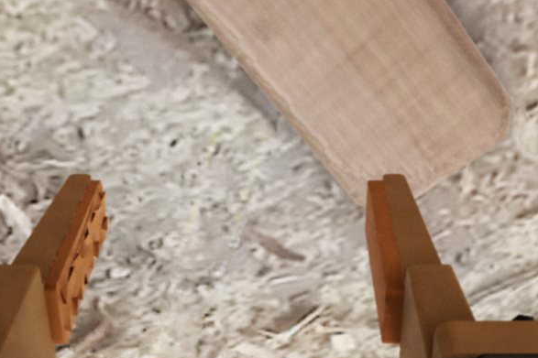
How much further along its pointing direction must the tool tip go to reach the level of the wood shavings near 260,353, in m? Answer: 0.05
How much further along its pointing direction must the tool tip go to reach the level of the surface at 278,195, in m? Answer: 0.05
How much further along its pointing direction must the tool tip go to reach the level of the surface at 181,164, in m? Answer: 0.05
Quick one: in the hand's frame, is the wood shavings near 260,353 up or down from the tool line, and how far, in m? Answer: down by 0.09
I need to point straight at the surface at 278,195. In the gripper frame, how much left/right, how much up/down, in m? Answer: right by 0.01, down by 0.03
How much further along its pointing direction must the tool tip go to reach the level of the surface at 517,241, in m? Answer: 0.06
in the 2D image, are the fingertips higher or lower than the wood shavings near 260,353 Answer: higher
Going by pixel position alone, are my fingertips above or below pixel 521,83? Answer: below
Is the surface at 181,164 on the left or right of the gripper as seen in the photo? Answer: left
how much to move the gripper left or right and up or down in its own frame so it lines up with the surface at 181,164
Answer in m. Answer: left by 0.02, down by 0.02
